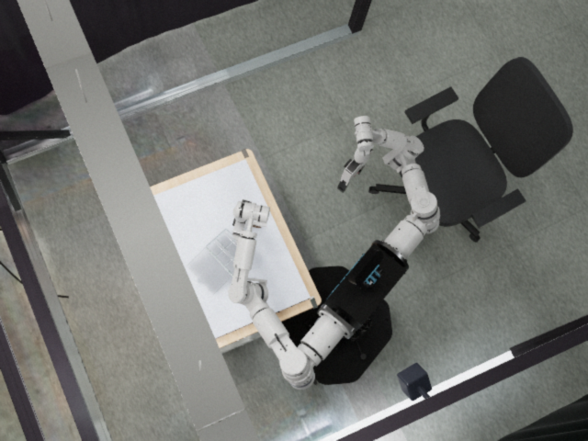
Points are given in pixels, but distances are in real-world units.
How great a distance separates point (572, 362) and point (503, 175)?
3.551 feet

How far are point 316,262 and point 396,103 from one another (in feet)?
3.35

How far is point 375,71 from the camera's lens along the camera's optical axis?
16.414 feet

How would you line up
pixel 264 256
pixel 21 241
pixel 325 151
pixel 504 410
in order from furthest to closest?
1. pixel 325 151
2. pixel 504 410
3. pixel 264 256
4. pixel 21 241

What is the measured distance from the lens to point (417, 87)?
4999mm

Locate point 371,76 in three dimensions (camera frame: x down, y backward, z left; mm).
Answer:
(-803, -4991, -434)

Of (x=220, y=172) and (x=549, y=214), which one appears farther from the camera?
(x=549, y=214)

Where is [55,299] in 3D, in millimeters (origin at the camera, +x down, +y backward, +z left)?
(389, -4425, 1181)

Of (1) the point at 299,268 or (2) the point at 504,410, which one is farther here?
(2) the point at 504,410

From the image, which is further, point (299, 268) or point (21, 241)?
point (299, 268)

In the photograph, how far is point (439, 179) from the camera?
434.2cm

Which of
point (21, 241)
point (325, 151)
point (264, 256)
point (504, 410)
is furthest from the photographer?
point (325, 151)

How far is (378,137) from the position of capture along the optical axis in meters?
3.66

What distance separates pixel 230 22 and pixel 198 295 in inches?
70.88

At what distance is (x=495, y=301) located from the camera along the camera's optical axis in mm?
4698

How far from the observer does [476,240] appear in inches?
186.66

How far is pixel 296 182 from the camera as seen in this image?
4.78 metres

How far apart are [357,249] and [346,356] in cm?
65.6

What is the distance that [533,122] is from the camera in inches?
156.69

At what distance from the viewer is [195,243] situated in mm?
3982

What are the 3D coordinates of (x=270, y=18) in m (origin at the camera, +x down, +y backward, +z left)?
(-1.135, -5.032, 0.132)

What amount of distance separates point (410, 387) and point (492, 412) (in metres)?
2.25

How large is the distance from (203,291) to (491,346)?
5.330 ft
